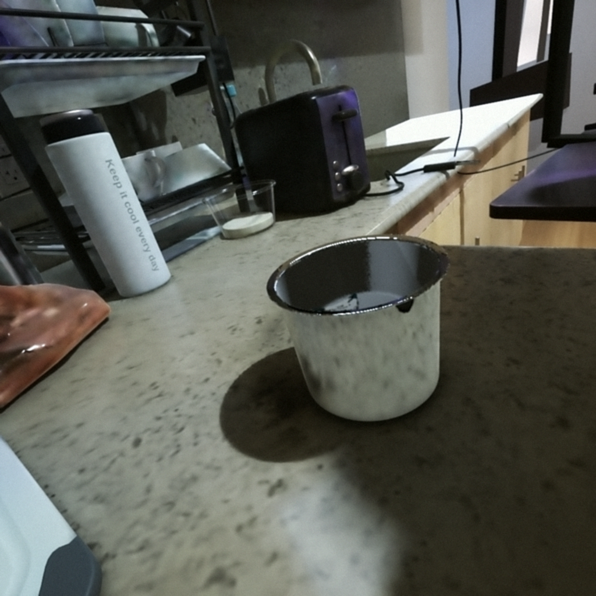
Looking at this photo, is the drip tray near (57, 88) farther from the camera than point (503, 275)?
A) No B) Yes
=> B
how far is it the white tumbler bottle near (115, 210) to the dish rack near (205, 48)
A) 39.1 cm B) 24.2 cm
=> A
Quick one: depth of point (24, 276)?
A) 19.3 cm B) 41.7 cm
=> B
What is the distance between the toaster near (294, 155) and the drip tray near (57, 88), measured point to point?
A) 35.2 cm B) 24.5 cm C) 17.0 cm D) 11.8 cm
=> A
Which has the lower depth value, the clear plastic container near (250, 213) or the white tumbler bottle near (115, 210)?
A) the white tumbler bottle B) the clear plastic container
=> A
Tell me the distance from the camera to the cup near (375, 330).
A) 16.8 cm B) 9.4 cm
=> A
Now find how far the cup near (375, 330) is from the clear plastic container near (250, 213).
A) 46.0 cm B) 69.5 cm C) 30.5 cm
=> A
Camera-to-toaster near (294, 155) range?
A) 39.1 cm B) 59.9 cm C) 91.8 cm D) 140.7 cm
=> B
